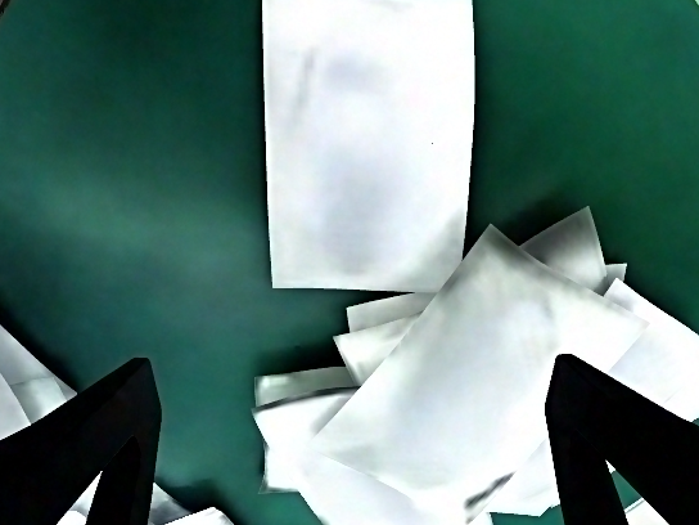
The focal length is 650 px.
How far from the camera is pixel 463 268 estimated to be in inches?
6.46

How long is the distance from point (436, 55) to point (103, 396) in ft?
0.369

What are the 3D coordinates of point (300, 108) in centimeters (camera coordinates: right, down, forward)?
(-1.3, -3.9, 16.1)

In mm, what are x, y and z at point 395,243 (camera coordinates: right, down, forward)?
(13, -5, 180)

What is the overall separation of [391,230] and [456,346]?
0.036 metres

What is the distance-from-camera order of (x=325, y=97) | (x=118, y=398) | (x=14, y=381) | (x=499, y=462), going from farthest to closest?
(x=14, y=381), (x=499, y=462), (x=325, y=97), (x=118, y=398)

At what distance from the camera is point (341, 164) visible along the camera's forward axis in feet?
0.548

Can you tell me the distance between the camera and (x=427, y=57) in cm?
15.4

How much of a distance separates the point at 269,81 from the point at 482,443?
11.4 cm

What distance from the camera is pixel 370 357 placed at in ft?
0.616

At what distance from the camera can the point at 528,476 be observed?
193 mm

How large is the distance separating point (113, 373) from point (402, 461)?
0.345 feet

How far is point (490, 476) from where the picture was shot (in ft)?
0.598

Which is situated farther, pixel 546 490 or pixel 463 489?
pixel 546 490

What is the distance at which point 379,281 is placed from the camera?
19.1cm

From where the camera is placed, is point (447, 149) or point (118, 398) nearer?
point (118, 398)

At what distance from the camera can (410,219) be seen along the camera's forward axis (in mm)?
176
